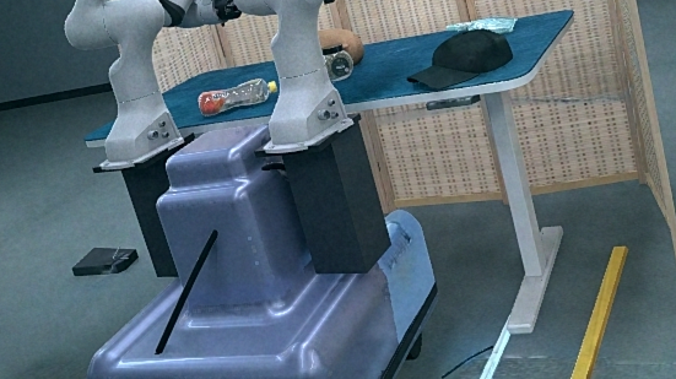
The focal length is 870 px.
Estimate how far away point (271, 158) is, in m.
2.070
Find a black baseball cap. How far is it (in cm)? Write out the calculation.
Location: (452, 55)
Endpoints: (406, 79), (506, 39)
Size in the image = √((506 - 406)² + (79 - 39)²) = 108 px
Physical size ≈ 27.4 cm
Distance from the camera = focal length × physical size / size in the image = 870 × 27.4 / 108 = 220.7 cm
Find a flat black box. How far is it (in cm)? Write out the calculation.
Location: (99, 260)
Endpoints: (77, 262), (136, 258)
Size in the image = √((136 - 77)² + (262 - 258)²) = 59 px
Physical size ≈ 25.9 cm
Distance from the camera = focal length × physical size / size in the image = 870 × 25.9 / 59 = 381.9 cm
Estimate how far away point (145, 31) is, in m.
2.134
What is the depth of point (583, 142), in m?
3.106
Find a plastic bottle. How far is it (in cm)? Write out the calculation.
Location: (238, 93)
Endpoints: (198, 106), (269, 88)
Size in the image = √((269 - 198)² + (106 - 88)²) = 73 px
Physical size ≈ 20.4 cm
Distance from the camera = focal length × physical size / size in the image = 870 × 20.4 / 73 = 243.1 cm
